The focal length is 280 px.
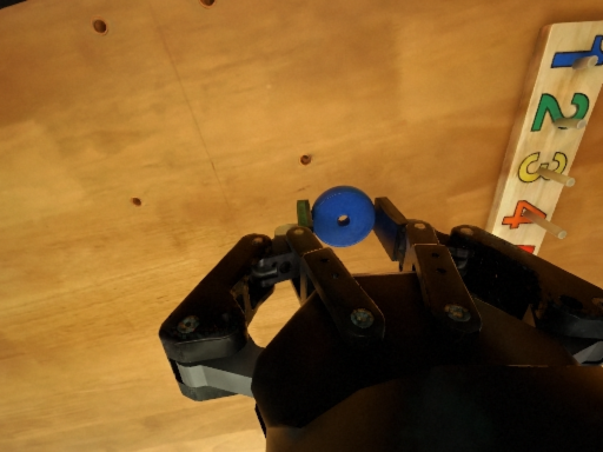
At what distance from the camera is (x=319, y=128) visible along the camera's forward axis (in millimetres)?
232

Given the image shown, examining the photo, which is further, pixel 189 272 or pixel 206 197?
pixel 189 272

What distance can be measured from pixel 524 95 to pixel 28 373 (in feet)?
1.996

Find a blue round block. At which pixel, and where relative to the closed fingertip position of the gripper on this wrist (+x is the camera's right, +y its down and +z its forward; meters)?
(343, 204), offset (-0.001, -0.004, -0.015)

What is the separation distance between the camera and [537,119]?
0.223 metres

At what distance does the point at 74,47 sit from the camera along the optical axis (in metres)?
0.201

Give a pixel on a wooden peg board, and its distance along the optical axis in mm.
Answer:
(563, 48), 202 mm

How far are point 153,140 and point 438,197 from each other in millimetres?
258

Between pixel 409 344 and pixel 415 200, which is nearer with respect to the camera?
pixel 409 344

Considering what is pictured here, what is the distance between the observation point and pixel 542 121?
22.4 cm

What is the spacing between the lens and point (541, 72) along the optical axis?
20.9cm

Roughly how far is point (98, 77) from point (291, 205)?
17.9 centimetres

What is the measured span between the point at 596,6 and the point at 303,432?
1.073 feet

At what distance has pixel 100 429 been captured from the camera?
404 millimetres

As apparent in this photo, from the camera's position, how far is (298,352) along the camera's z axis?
0.072 metres

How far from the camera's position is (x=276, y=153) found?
240 millimetres

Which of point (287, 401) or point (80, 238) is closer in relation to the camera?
point (287, 401)

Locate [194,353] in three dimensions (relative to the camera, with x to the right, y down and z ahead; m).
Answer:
(-0.029, 0.034, 0.075)

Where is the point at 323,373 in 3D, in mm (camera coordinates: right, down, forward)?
(5, 35, 66)
